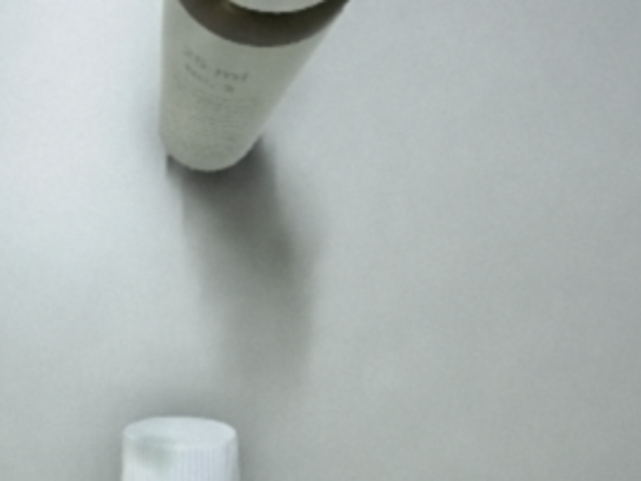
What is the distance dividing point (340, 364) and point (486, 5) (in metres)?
0.097

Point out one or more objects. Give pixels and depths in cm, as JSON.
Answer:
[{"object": "small bottle", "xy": [243, 20], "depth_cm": 5.6}]

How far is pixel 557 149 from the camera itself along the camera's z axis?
0.480 feet

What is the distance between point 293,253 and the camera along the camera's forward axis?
0.120 metres

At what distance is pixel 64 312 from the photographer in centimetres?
9.9

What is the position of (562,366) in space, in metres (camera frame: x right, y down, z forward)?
(0.049, 0.029, 0.139)

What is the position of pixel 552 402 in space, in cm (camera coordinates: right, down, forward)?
(4.6, 3.7, 13.7)

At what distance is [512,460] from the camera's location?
0.132 meters

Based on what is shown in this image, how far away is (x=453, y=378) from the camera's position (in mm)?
129

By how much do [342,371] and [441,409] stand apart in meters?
0.024

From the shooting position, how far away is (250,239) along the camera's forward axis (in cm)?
11.7

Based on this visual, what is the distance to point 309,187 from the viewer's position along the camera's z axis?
123mm

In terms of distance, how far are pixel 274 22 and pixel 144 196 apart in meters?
0.065

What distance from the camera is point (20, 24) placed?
0.337ft

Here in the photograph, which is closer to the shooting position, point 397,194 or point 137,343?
point 137,343
